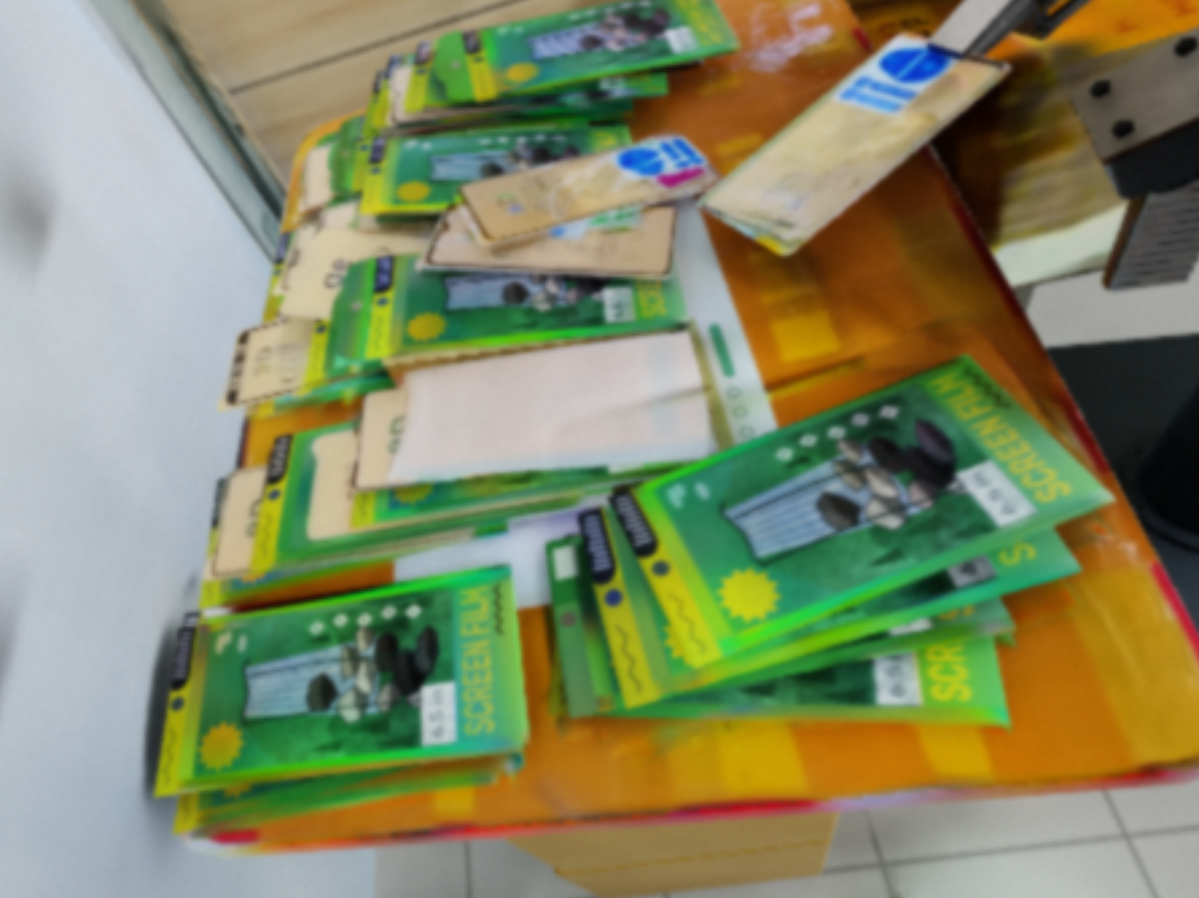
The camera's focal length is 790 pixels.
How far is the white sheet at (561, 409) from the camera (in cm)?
44.2
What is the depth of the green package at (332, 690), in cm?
41.4
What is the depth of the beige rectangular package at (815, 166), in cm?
45.7
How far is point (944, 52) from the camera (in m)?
0.453
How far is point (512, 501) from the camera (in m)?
0.422
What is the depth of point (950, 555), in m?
0.328
